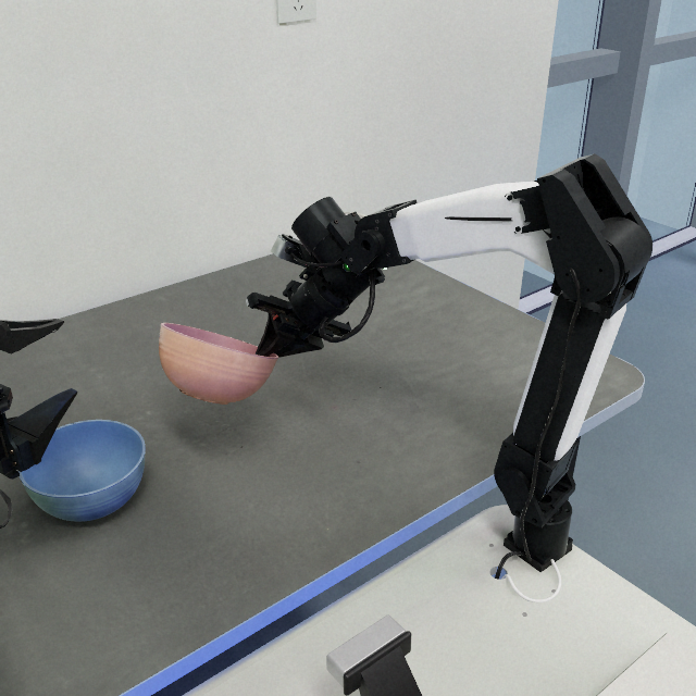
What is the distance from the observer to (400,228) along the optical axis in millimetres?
823

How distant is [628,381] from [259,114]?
82.4cm

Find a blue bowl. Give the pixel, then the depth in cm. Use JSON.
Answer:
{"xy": [82, 452], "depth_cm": 100.7}

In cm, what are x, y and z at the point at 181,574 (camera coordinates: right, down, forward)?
(-18.7, 25.4, 87.2)

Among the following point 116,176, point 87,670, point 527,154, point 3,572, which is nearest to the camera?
point 87,670

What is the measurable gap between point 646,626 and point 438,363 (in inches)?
21.68

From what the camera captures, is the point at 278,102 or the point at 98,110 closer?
the point at 98,110

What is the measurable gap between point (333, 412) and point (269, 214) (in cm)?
59.3

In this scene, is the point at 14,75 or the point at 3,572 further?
the point at 14,75

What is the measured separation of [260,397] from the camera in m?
1.172

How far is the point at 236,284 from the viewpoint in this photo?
1.502m

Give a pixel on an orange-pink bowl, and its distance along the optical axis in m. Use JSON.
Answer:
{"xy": [208, 380], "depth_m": 0.891}

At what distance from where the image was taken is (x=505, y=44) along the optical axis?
1803 mm

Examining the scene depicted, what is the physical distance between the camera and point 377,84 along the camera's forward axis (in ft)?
5.316

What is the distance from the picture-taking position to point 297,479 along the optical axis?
101.2 centimetres

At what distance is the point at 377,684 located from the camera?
24.89 inches

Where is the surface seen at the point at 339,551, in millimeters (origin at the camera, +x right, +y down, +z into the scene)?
(-9, 237, 902)

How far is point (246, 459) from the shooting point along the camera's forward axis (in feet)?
3.433

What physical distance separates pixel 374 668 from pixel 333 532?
0.984 ft
